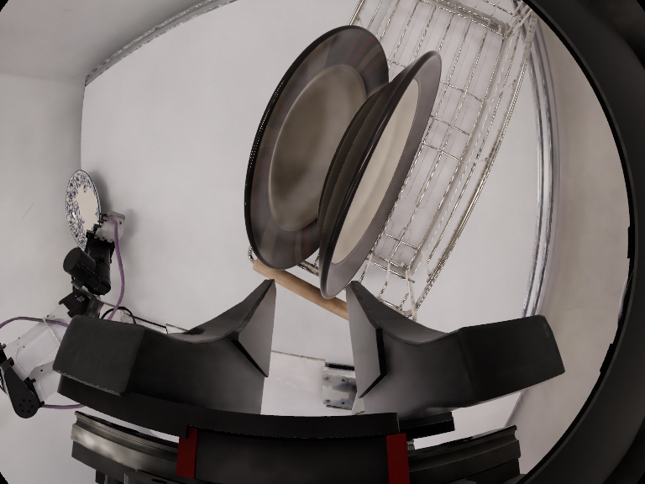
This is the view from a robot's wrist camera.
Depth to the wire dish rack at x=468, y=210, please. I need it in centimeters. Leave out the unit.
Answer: 22.2
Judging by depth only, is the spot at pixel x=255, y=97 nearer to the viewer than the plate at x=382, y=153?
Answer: no
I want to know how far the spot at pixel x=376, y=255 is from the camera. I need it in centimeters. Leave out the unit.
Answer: 36.3
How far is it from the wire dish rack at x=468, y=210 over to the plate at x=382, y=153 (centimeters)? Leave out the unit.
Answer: 10.0
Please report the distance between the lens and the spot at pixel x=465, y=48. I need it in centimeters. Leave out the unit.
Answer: 28.3
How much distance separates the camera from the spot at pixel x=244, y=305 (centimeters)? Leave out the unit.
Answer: 10.6
